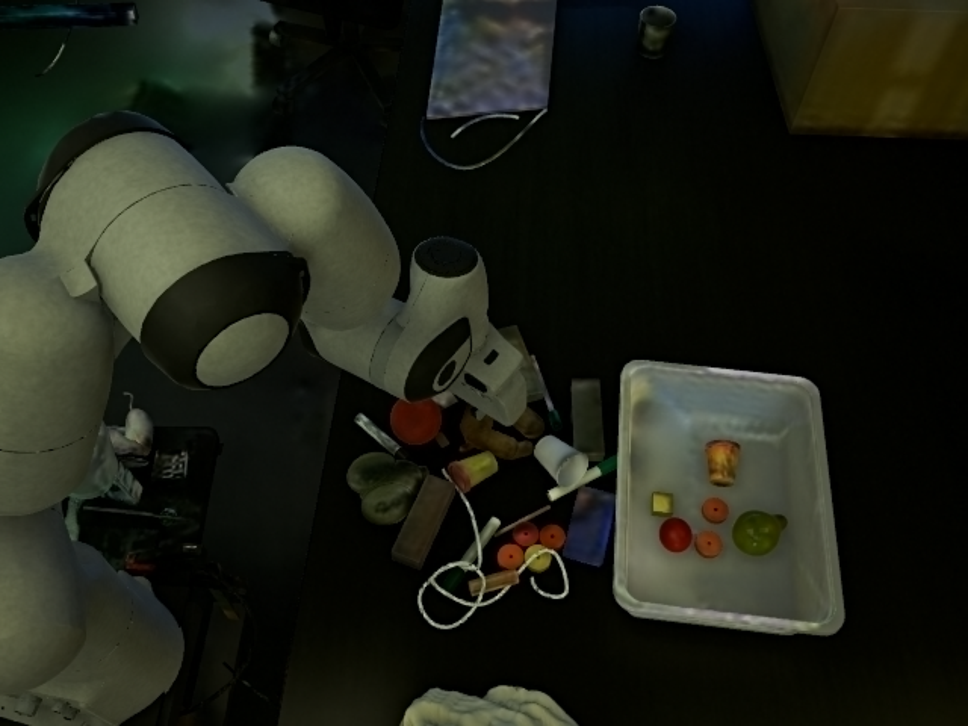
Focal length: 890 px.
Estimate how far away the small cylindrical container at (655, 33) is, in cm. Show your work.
True size ~ 10.3 cm
Edge pixels: (652, 58), (659, 6)
Size in pixels = sqrt((659 - 652)**2 + (58 - 6)**2) = 52 px
Distance = focal length * true size / size in pixels = 890 * 10.3 / 52 = 176.3 cm
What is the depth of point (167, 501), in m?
1.18
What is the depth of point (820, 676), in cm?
112.7
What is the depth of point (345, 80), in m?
2.88
